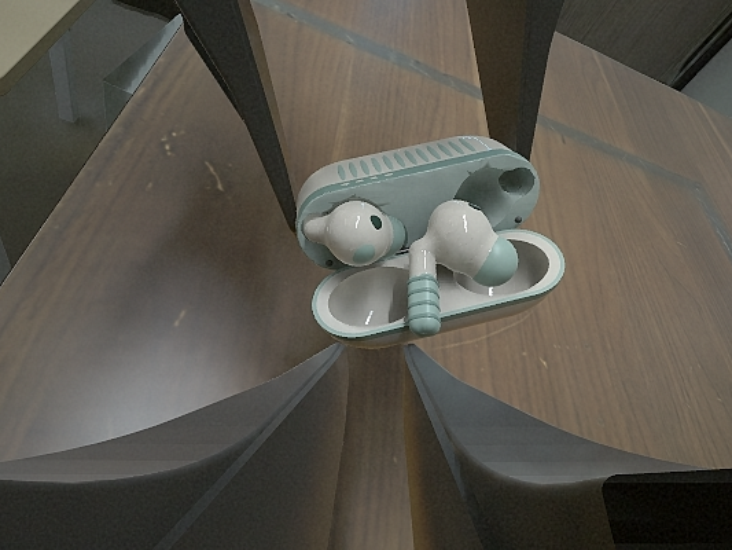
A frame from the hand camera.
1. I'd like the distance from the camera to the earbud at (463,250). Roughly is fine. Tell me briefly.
Relative to the camera, the earbud at (463,250) sits at a depth of 10 centimetres.
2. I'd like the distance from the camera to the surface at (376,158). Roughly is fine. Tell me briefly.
Relative to the camera, the surface at (376,158) sits at a depth of 13 centimetres.
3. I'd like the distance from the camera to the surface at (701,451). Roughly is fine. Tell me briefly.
Relative to the camera, the surface at (701,451) sits at a depth of 25 centimetres.
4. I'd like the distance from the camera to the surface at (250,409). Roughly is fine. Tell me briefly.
Relative to the camera, the surface at (250,409) sits at a depth of 6 centimetres.
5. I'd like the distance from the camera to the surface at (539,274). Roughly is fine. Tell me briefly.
Relative to the camera, the surface at (539,274) sits at a depth of 12 centimetres.
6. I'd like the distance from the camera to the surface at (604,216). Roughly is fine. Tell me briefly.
Relative to the camera, the surface at (604,216) sits at a depth of 36 centimetres.
